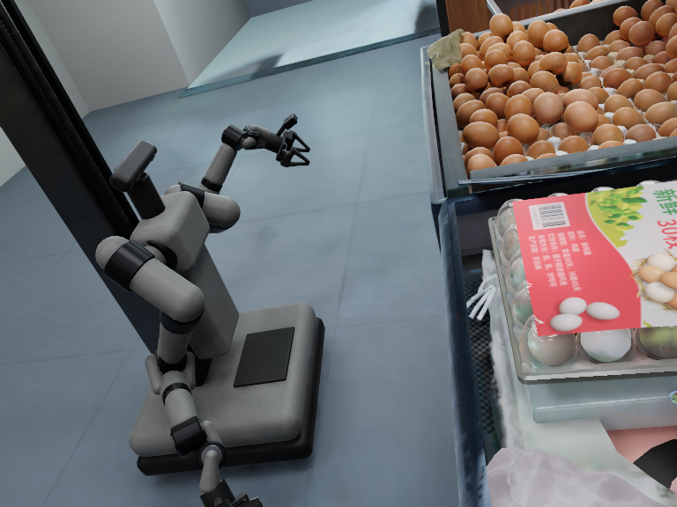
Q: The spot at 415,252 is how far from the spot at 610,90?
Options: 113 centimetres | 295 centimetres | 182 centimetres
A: 113 centimetres
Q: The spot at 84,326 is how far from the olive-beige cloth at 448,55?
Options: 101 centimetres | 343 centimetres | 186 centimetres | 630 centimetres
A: 186 centimetres
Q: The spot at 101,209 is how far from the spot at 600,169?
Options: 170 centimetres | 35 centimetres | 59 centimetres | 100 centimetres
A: 100 centimetres
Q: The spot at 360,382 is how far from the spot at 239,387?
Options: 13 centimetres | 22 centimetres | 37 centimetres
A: 37 centimetres
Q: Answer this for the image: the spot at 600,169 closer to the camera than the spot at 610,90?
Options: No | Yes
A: Yes
